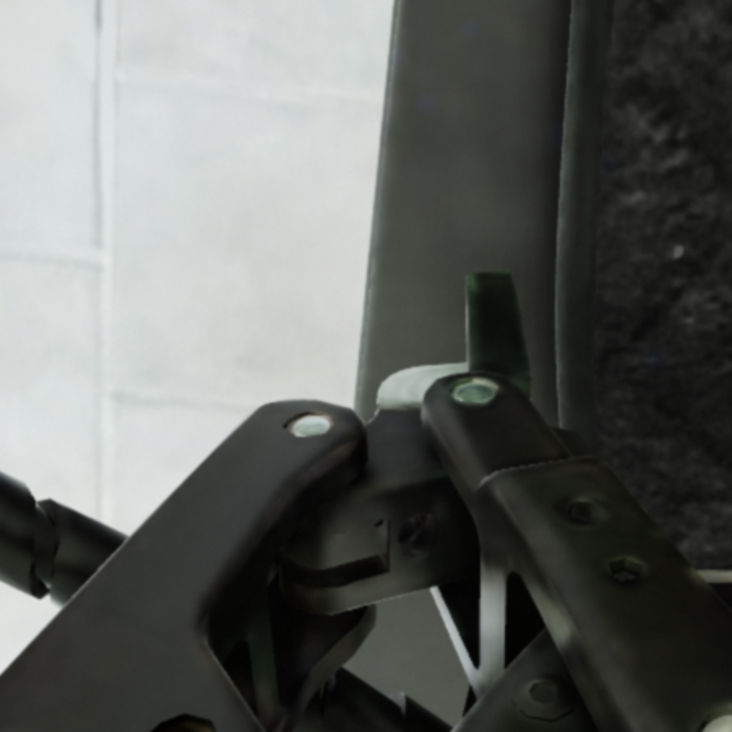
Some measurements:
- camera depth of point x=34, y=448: 1.073 metres
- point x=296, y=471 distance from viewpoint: 0.108 metres
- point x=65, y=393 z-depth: 1.045 metres
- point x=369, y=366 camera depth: 0.190 metres
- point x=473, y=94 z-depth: 0.167 metres
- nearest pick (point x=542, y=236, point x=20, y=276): point x=542, y=236
